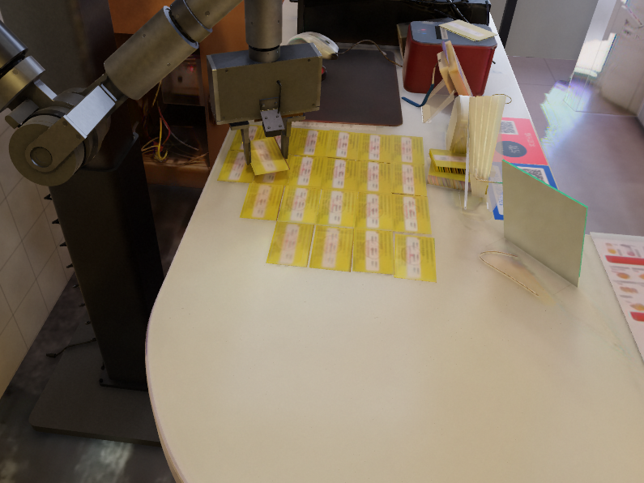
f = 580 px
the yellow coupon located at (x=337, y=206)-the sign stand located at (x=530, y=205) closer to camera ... The sign stand
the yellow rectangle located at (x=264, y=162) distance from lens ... 888 mm
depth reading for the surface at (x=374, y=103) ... 1117 mm
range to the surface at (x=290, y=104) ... 824 mm
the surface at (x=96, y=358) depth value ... 1634 mm
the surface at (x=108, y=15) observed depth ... 1061 mm
